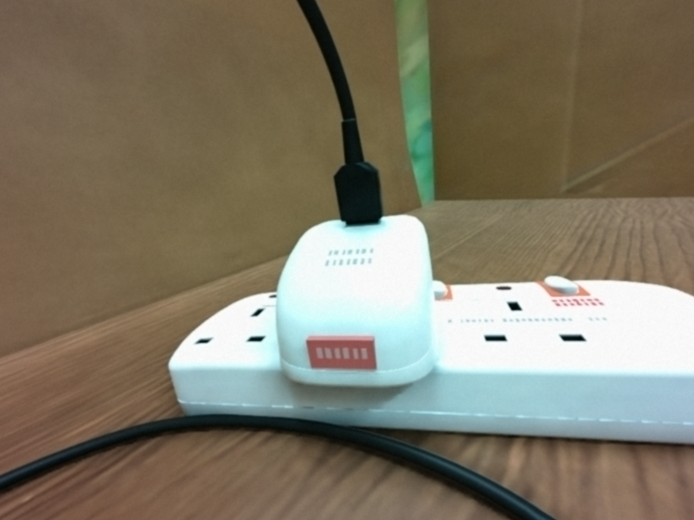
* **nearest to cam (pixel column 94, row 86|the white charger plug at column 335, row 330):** white charger plug at column 335, row 330
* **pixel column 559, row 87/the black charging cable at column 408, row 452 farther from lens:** pixel column 559, row 87
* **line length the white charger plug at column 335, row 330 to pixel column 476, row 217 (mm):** 367
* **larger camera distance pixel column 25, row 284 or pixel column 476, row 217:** pixel column 476, row 217
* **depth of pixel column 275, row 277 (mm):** 272
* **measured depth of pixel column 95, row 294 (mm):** 230
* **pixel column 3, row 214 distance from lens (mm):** 205
